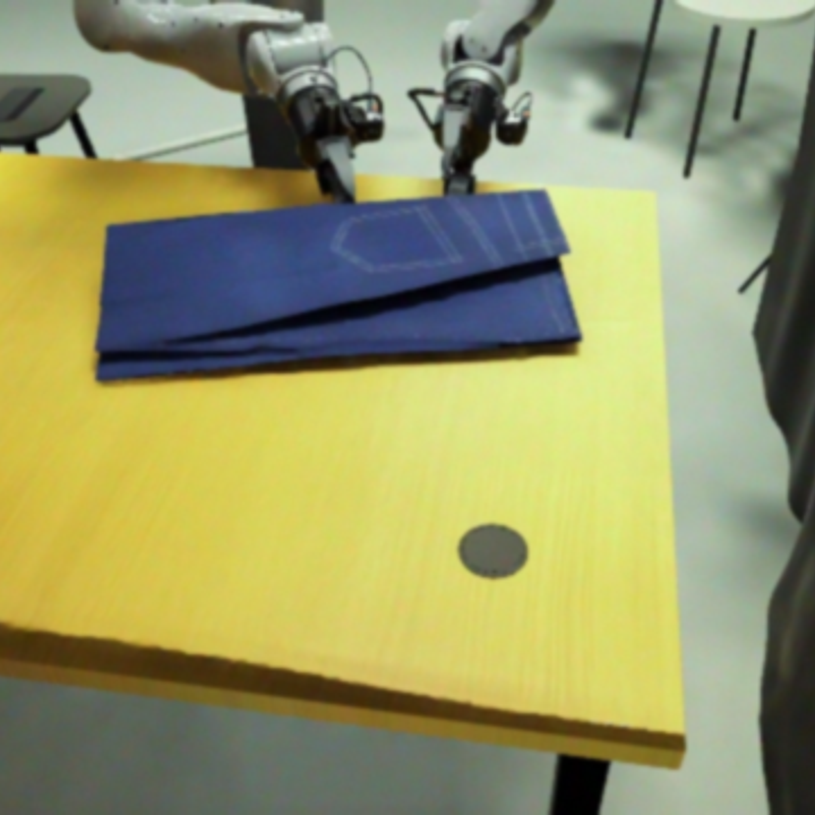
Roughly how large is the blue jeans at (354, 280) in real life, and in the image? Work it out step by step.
Physical size ≈ 50.7 cm
Edges: (100, 301), (560, 264)
Size in pixels = √((560 − 100)² + (301 − 264)²) = 461 px
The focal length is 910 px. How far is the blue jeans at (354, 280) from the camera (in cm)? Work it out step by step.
Distance = focal length × physical size / size in pixels = 910 × 50.7 / 461 = 100.1 cm
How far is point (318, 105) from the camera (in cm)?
110.1
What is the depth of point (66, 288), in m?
1.073
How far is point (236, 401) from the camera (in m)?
0.914
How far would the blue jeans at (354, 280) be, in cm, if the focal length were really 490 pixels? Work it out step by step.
Distance = focal length × physical size / size in pixels = 490 × 50.7 / 461 = 53.9 cm
